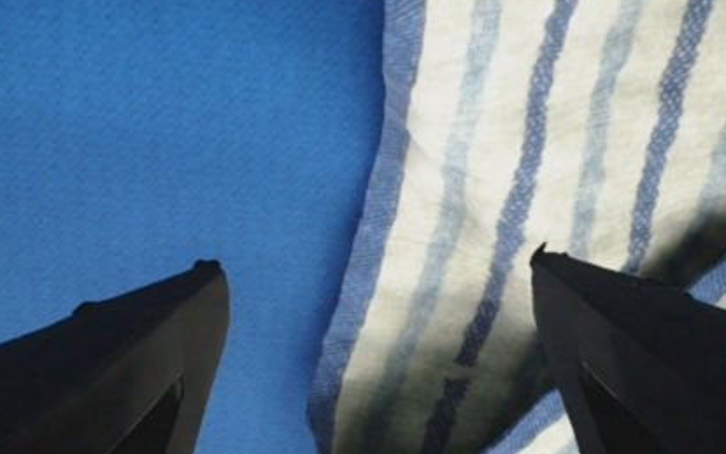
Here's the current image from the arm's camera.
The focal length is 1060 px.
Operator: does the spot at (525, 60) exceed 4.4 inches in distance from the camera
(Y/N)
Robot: Y
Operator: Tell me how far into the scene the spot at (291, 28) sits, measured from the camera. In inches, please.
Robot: Somewhere near 7.3 inches.
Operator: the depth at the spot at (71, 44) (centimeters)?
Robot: 18.7 centimeters or so.
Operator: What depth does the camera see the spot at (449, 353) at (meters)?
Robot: That's 0.217 meters.
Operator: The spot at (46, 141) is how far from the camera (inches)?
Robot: Looks like 7.7 inches.
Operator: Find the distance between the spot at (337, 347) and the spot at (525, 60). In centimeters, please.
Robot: They're about 7.4 centimeters apart.
